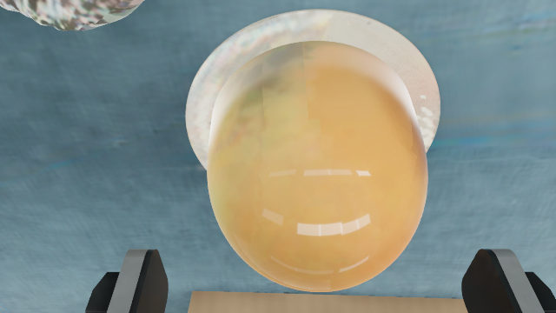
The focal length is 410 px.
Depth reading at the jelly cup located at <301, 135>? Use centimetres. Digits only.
10.2

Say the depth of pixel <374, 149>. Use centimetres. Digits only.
10.2

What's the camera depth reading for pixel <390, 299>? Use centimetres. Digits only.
23.2

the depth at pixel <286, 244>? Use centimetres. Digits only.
10.3

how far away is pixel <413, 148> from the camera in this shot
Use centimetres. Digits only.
11.1

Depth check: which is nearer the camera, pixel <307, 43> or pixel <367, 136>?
pixel <367, 136>

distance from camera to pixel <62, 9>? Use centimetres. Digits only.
8.8

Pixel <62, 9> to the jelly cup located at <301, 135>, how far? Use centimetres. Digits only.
6.0

